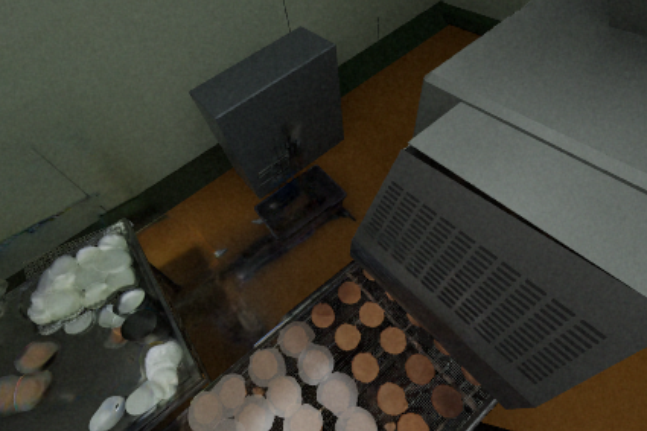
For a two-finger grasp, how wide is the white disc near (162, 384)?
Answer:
11.6 centimeters
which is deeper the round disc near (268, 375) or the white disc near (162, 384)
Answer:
The white disc
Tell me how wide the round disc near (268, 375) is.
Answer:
13.7 centimeters
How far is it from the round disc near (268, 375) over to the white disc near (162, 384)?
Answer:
52.8 centimeters
